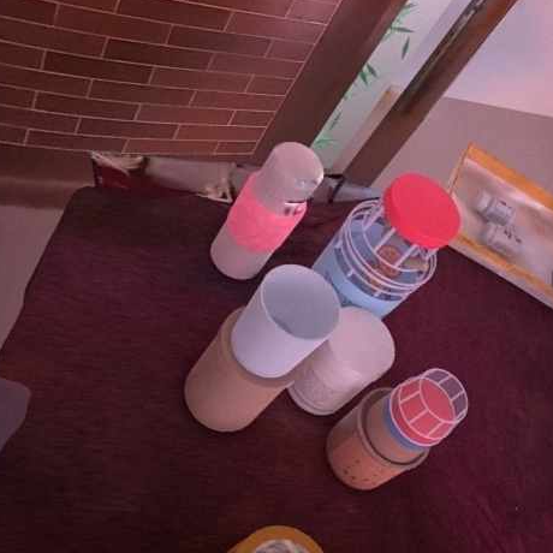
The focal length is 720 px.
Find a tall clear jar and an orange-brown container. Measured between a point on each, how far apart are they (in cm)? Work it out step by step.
Tall clear jar: at (360, 256), depth ≈ 73.8 cm
Orange-brown container: at (345, 451), depth ≈ 75.4 cm
Difference in the image plane ≈ 20.3 cm
Depth difference = 75.4 - 73.8 = 1.6 cm
Total distance = √(difference in the image plane² + depth difference²) = √(20.3² + 1.6²) = 20.4 cm
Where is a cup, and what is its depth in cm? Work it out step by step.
Position in the image: (229, 373)
Opposite edges: (226, 319), (295, 378)
Size in the image = √((295 - 226)² + (378 - 319)²) = 91 px
Actual size ≈ 8.6 cm
Distance = focal length × actual size / size in the image = 720 × 8.6 / 91 = 68.0 cm
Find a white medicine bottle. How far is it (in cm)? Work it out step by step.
Position in the image: (505, 239)
Opposite edges: (493, 234), (519, 250)
Size in the image = √((519 - 493)² + (250 - 234)²) = 31 px
Actual size ≈ 4.9 cm
Distance = focal length × actual size / size in the image = 720 × 4.9 / 31 = 113.8 cm
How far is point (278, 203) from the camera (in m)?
0.757
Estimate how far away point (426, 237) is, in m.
0.705
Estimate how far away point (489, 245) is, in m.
1.128
